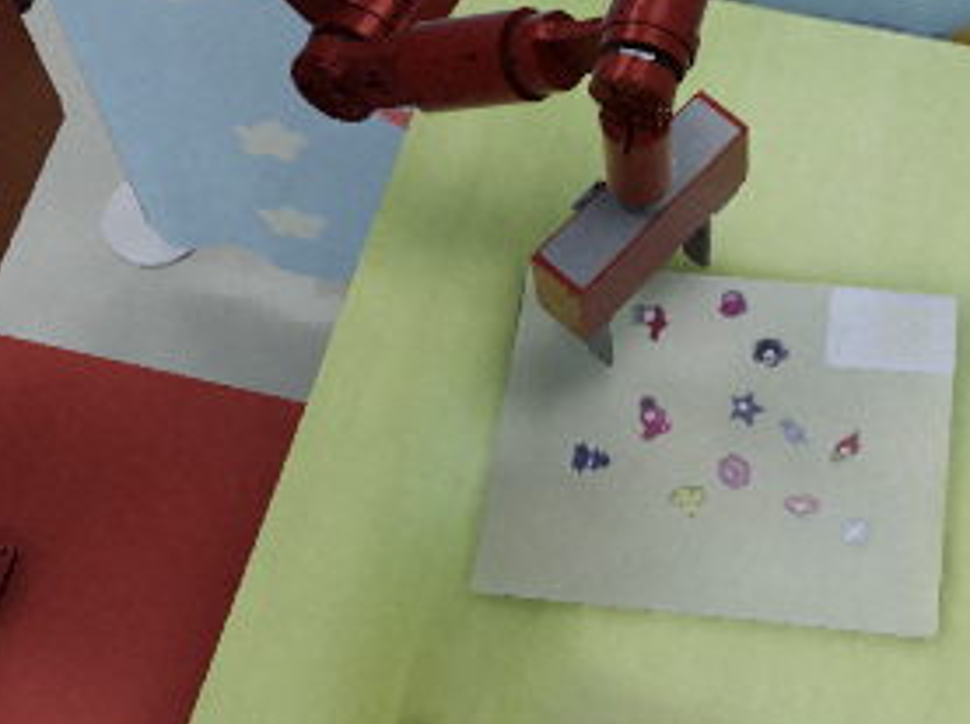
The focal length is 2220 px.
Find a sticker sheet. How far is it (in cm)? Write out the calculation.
Position in the image: (744, 575)
Endpoints: (497, 422), (948, 467)
Size in the image = √((948 − 497)² + (467 − 422)²) = 453 px
True size ≈ 31.9 cm
Distance from the camera = focal length × true size ÷ size in the image = 2220 × 31.9 ÷ 453 = 156.3 cm
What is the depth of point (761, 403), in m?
1.573
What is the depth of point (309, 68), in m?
1.466
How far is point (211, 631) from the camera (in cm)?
198.9
